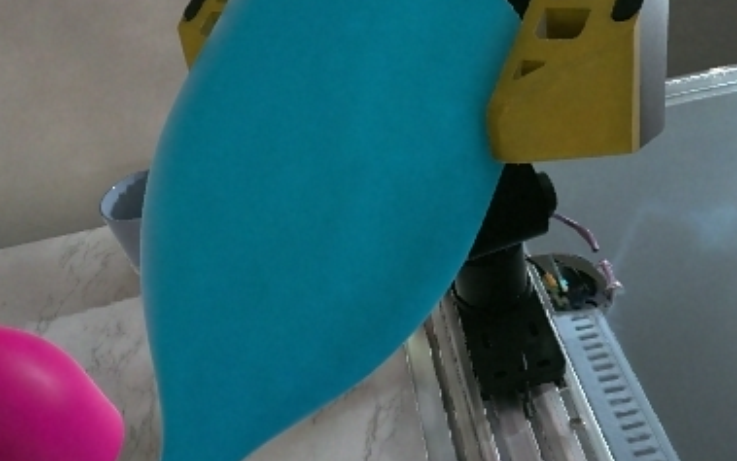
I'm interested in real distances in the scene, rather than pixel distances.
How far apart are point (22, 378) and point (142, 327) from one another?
34.1cm

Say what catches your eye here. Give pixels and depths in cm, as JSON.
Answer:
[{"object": "blue wine glass", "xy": [317, 59], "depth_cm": 13.4}, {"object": "pink wine glass", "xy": [28, 405], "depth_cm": 35.2}]

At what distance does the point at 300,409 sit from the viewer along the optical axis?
14.1 cm

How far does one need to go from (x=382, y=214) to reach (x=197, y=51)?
95mm

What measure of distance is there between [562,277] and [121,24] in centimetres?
53.7

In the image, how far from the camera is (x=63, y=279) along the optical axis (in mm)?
771

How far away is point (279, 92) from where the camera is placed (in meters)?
0.132

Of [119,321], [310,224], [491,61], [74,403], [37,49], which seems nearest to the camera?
[310,224]

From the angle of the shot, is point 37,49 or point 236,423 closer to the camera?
point 236,423

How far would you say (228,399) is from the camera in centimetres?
13.4

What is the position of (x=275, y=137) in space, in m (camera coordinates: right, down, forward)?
(-0.018, -0.018, 0.130)

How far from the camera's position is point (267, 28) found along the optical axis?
5.53 inches

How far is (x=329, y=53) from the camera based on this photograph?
0.134 metres

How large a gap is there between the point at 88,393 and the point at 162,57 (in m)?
0.487

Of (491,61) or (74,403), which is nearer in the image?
(491,61)

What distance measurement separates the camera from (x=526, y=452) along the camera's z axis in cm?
51.3

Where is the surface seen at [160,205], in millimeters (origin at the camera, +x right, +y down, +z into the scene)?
(-42, -5, 139)

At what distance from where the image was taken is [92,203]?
889 millimetres
